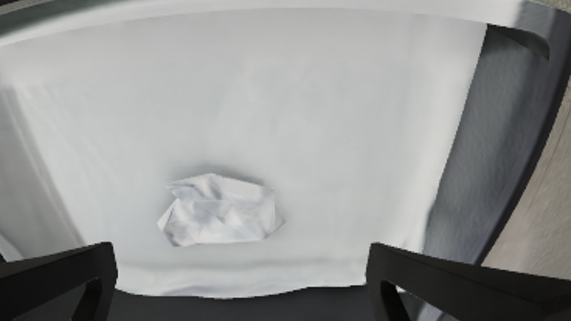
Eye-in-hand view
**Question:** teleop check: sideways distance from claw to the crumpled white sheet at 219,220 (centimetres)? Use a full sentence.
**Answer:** The side-to-side move that centers the gripper on the crumpled white sheet at 219,220 is 2.1 centimetres left.

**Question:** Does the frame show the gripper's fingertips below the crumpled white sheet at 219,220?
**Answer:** Yes.

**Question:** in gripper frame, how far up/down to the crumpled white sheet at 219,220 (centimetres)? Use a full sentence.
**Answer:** The gripper's vertical error to the crumpled white sheet at 219,220, expressed in its own frame, is 6.3 centimetres down.

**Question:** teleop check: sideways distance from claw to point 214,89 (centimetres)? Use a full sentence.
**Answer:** The side-to-side move that centers the gripper on point 214,89 is 1.9 centimetres left.

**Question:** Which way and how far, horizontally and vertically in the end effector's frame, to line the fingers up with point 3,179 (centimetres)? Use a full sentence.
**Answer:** To center point 3,179 on the tool axis, the gripper moves 22.2 centimetres left and 2.6 centimetres down.

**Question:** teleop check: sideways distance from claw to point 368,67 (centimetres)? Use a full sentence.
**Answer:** The side-to-side move that centers the gripper on point 368,67 is 8.0 centimetres right.

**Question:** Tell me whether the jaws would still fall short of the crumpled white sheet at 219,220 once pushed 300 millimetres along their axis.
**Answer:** no

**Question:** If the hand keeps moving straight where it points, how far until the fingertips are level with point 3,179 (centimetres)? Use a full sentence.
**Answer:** Point 3,179 lies ahead of the gripper tips, along the gripper axis, by 15.2 centimetres.

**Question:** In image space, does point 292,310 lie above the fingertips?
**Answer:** No.

